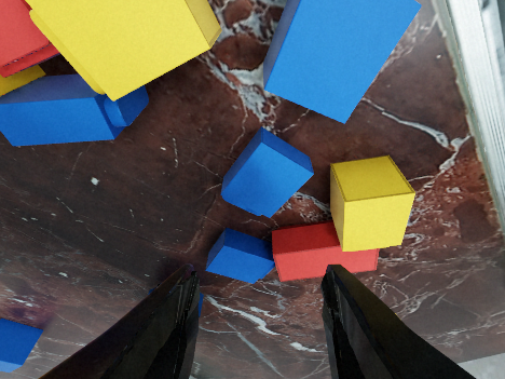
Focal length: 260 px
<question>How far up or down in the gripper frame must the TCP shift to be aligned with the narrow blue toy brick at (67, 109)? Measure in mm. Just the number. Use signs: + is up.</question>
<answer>52</answer>
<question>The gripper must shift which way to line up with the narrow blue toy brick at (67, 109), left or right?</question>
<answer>left</answer>
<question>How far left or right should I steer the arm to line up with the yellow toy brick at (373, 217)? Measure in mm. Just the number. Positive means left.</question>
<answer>-54</answer>
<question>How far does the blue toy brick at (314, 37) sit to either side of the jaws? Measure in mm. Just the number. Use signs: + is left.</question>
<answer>-16</answer>
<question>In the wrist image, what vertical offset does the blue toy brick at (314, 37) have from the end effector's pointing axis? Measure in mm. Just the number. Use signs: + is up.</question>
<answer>73</answer>
